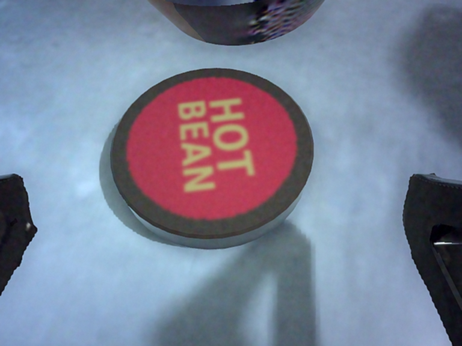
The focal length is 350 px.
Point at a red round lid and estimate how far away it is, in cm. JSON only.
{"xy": [210, 136], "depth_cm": 12.4}
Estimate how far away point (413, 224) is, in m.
0.08
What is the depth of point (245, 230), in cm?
10.8
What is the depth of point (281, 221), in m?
0.12
